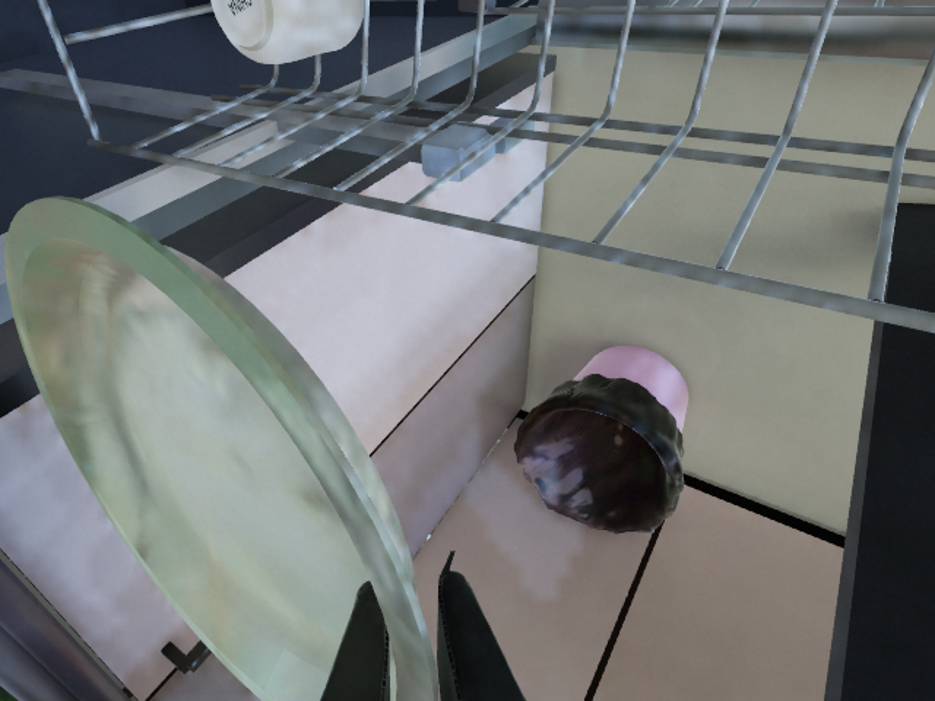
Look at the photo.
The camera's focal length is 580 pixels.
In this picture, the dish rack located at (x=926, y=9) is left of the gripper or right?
right
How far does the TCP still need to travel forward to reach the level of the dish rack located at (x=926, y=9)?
about 313 mm
